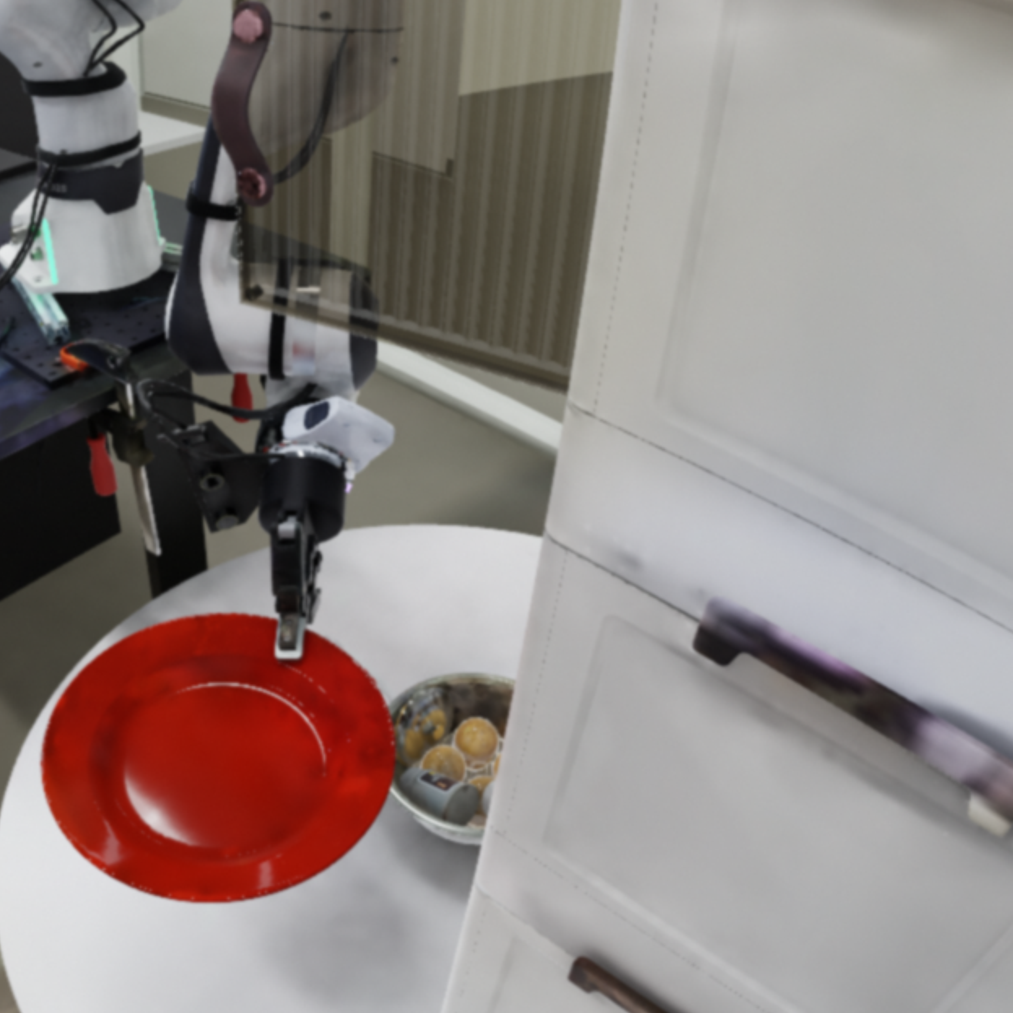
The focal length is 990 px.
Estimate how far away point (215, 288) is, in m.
0.785
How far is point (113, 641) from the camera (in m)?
1.115
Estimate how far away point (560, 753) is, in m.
0.468
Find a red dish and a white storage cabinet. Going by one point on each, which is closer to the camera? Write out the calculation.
Red dish: at (158, 722), depth ≈ 75.5 cm
White storage cabinet: at (778, 774), depth ≈ 38.0 cm
Comparison: 38.0 < 75.5
Closer: white storage cabinet
